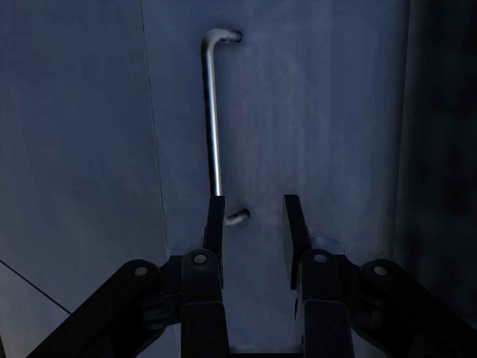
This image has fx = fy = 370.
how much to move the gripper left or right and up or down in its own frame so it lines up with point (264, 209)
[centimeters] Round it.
right: 1 cm / down: 3 cm

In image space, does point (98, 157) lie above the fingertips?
yep

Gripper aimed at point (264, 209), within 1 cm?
nope

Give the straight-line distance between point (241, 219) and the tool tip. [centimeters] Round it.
5 cm

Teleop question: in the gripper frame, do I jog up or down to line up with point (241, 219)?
down

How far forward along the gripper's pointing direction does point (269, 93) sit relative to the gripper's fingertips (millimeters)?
55 mm

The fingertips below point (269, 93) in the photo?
yep

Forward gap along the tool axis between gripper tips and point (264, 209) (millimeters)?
41 mm

